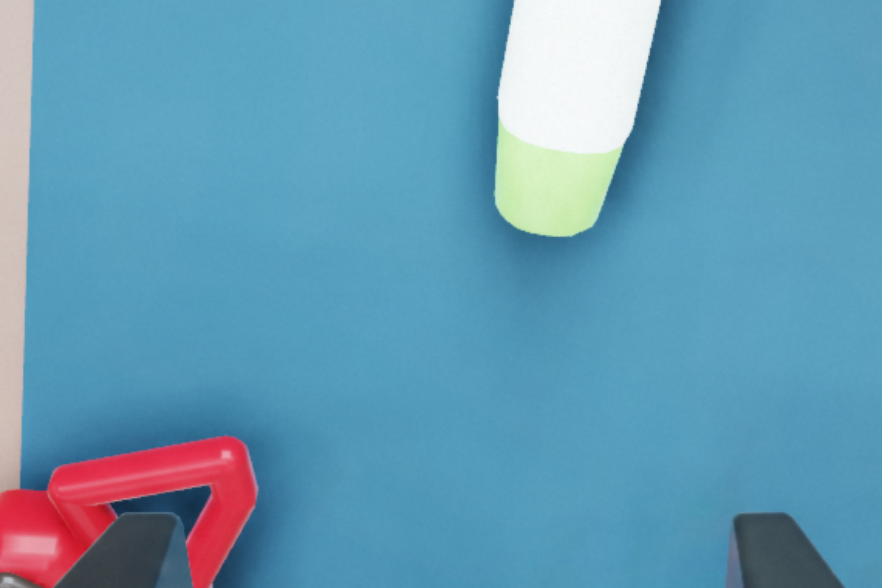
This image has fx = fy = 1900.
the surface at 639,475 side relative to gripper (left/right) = Right.
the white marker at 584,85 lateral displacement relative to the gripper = Right by 0.9 centimetres.
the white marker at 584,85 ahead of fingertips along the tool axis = 3.5 centimetres.
